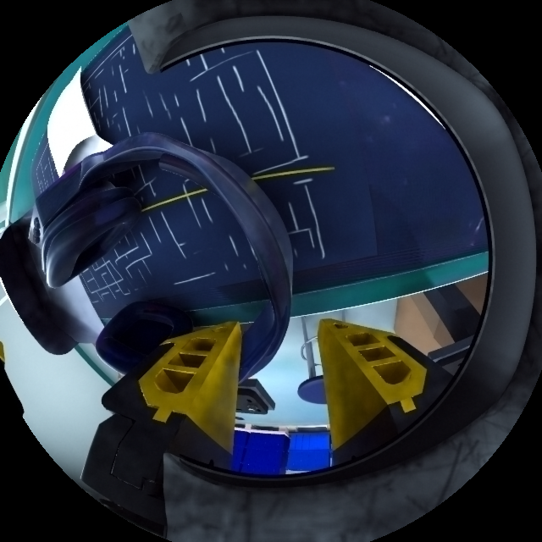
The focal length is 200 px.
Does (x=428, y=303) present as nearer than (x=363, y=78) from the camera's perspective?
No

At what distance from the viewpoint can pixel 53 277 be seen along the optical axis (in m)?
0.068

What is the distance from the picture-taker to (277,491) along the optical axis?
0.029ft

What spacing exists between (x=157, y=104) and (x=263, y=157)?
0.091 metres

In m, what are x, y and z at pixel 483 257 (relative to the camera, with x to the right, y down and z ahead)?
(0.192, -0.013, 0.104)

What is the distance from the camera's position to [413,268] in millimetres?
121

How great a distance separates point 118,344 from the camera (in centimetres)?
12.2

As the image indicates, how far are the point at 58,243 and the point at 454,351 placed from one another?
349 mm

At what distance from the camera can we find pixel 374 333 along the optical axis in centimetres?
7.0

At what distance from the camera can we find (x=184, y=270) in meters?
0.153

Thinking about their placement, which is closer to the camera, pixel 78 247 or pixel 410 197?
pixel 78 247

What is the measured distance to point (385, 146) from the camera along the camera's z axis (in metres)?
0.087

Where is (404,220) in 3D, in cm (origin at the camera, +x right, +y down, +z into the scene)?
(8.7, -3.3, 10.7)

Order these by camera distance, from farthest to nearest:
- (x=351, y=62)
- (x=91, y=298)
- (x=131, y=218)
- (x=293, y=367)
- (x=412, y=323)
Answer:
(x=293, y=367), (x=412, y=323), (x=91, y=298), (x=131, y=218), (x=351, y=62)

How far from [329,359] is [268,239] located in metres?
0.057

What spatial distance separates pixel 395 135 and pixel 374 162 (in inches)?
0.94

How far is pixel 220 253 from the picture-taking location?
14.0 cm
